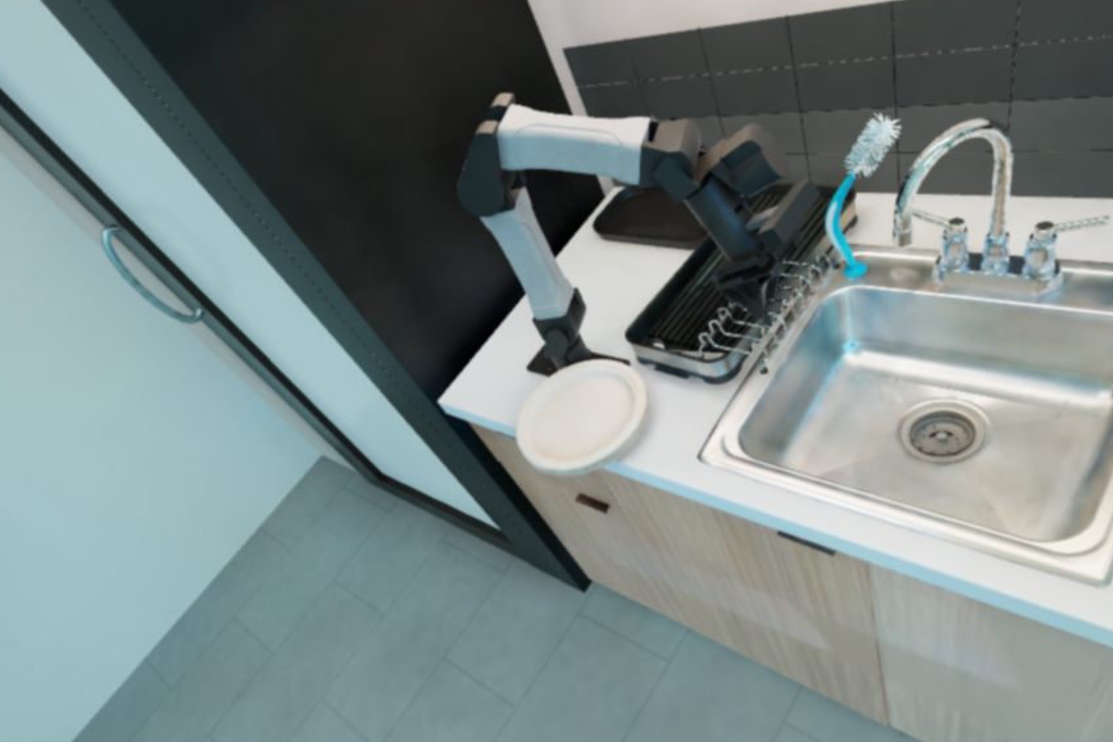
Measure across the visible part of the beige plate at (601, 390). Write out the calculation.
Actual size ≈ 22.0 cm
Edges: (518, 445), (643, 383)
Size in pixels = √((643 − 518)² + (445 − 383)²) = 140 px
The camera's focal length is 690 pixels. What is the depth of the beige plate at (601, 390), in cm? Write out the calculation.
Distance = focal length × actual size ÷ size in pixels = 690 × 22.0 ÷ 140 = 108.4 cm
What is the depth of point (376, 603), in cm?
225.9
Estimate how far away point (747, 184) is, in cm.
81.5
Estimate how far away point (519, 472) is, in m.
1.451
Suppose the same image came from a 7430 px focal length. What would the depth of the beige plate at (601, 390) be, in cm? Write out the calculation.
Distance = focal length × actual size ÷ size in pixels = 7430 × 22.0 ÷ 140 = 1167.6 cm
